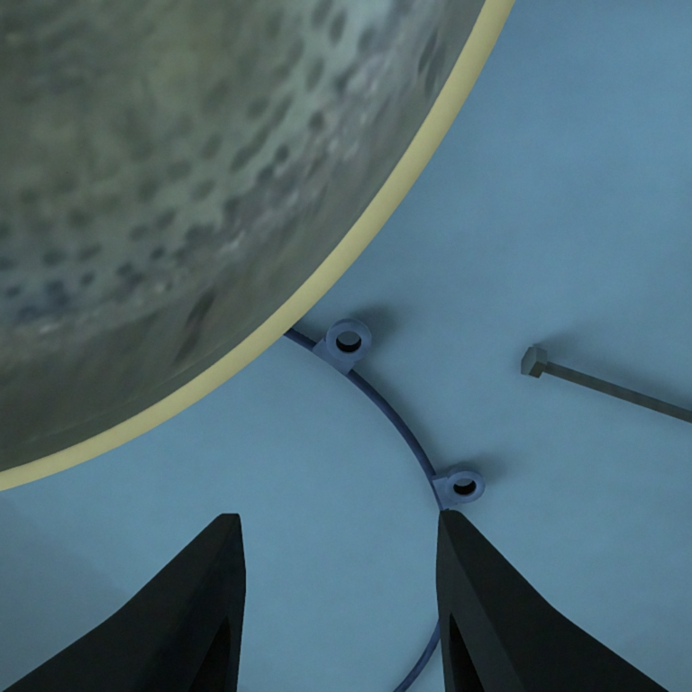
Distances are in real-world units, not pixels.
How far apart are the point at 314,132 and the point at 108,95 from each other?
0.243 ft

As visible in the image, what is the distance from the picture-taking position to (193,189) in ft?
0.725

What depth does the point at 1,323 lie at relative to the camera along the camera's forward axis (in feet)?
0.736

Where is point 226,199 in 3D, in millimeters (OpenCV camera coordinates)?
(-35, -43, 215)

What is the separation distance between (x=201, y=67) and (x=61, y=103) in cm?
4.9

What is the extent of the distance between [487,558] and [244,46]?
17.4 centimetres

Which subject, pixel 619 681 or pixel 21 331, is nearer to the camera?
pixel 619 681

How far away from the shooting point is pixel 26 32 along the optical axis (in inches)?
9.12

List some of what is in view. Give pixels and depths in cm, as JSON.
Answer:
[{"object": "blue hoop", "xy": [444, 489], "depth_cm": 33.7}, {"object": "metal bolt", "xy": [532, 356], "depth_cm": 30.5}]

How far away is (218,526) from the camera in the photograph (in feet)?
0.333

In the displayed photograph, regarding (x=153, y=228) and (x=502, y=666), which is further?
(x=153, y=228)

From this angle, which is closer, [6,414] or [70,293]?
[6,414]

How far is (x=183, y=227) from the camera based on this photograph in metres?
0.220

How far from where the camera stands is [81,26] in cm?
22.8

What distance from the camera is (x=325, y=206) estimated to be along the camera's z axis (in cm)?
17.4

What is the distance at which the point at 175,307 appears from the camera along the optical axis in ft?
0.673

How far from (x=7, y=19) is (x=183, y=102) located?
6.6 cm

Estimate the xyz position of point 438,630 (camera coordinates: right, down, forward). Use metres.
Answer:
(0.048, 0.149, 0.384)
